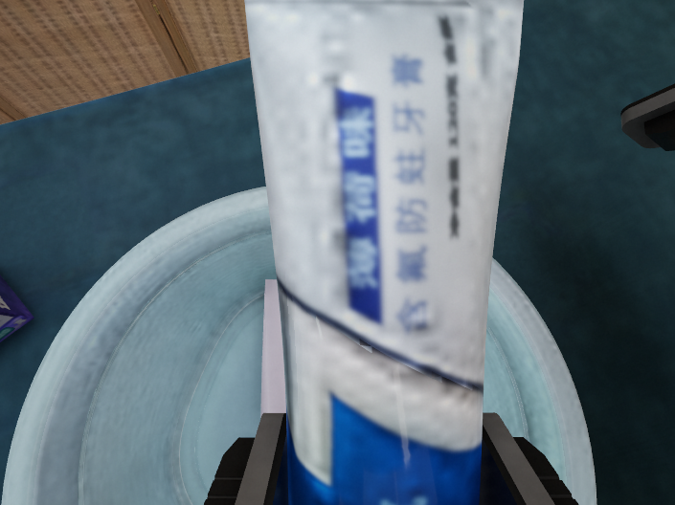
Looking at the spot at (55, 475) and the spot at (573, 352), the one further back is the spot at (573, 352).
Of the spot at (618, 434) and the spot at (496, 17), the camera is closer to the spot at (496, 17).
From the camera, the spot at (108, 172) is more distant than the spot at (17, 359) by 0.046 m.
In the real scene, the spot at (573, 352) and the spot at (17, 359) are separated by 0.400 m, point to point.
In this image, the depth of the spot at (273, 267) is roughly 0.251 m.
